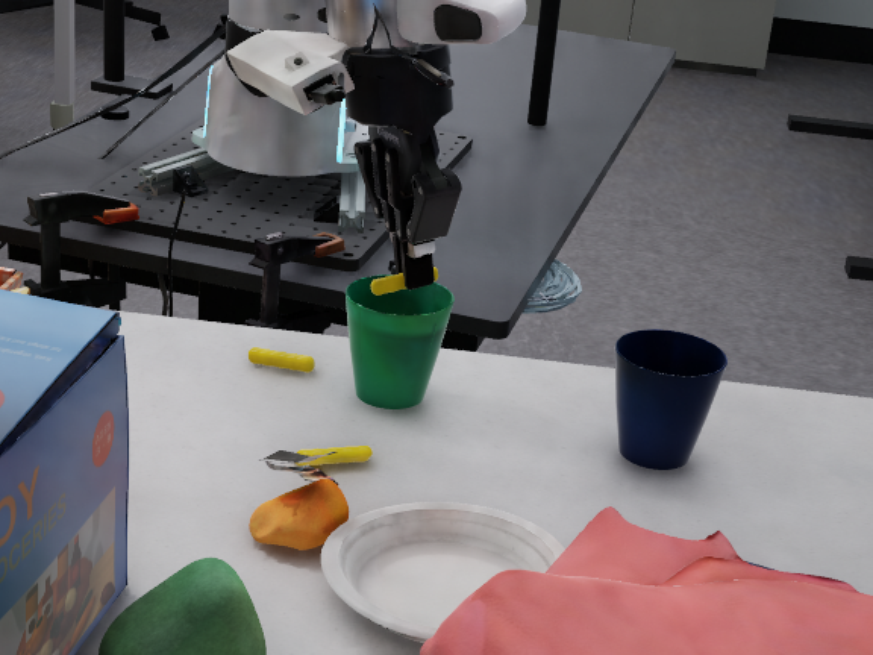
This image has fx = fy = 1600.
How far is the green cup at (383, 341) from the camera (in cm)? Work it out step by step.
True span ≈ 6.8 cm
Opposite edges: (348, 341), (442, 341)
Span in pixels = 442 − 348 = 94 px
Depth = focal length × true span / span in pixels = 1600 × 6.8 / 94 = 115.7 cm
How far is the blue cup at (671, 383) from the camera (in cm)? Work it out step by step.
True span ≈ 10.3 cm
Opposite edges: (671, 330), (671, 469)
Span in pixels = 469 − 330 = 139 px
Depth = focal length × true span / span in pixels = 1600 × 10.3 / 139 = 118.6 cm
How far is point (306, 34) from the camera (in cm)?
108.6
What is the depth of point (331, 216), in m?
1.618
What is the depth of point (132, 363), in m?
1.207
